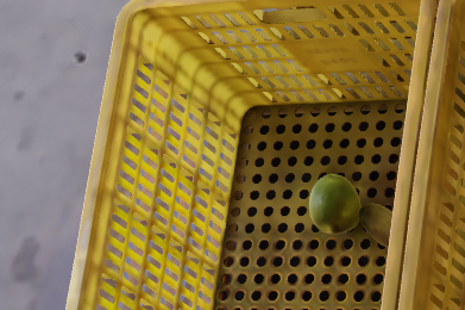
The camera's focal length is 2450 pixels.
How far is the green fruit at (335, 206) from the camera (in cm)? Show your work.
Physical span ≈ 6.2 cm
Edges: (335, 174), (335, 233)
Span in pixels = 233 - 174 = 59 px
Distance = focal length * physical span / span in pixels = 2450 * 6.2 / 59 = 257.5 cm
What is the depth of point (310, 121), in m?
2.628
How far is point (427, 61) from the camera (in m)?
2.287
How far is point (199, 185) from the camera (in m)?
2.608
